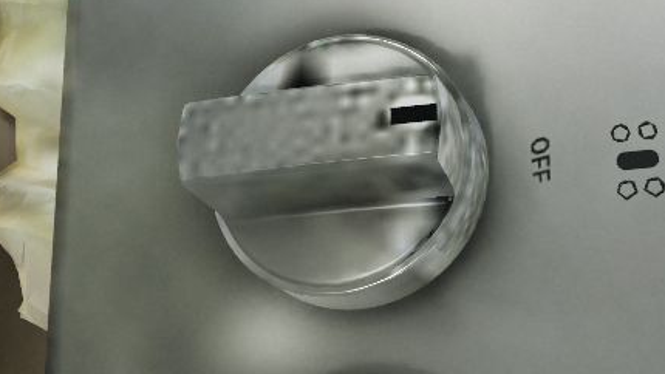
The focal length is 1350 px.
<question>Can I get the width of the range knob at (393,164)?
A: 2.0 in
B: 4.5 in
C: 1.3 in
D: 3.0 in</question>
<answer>A: 2.0 in</answer>
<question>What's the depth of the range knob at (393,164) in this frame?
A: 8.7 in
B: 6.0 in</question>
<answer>A: 8.7 in</answer>
